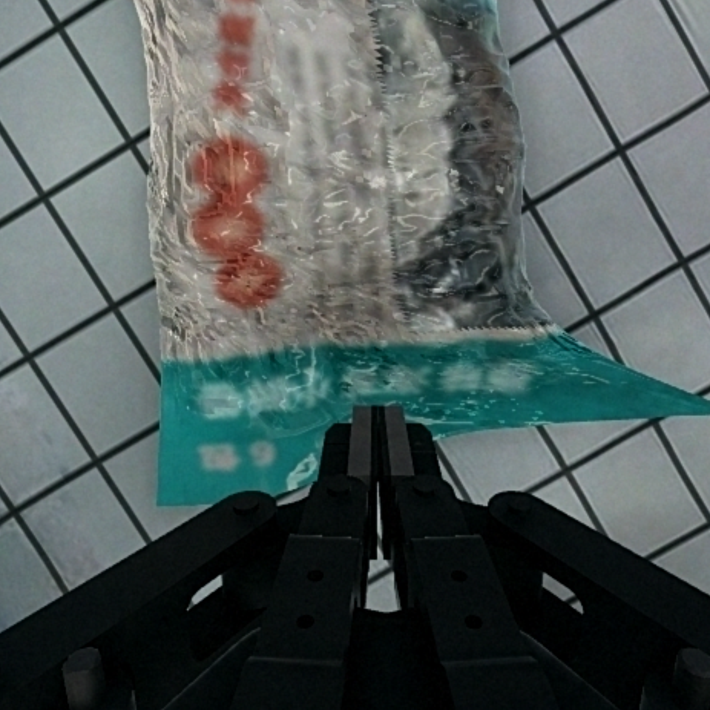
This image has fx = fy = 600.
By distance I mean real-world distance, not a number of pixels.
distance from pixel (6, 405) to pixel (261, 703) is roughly 20.0cm
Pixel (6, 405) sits 23.3cm from the camera.
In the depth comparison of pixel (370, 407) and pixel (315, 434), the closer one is pixel (370, 407).
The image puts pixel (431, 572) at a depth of 9.7cm.
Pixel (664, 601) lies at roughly 9.8cm from the camera.
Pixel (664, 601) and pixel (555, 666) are 2.3cm apart.
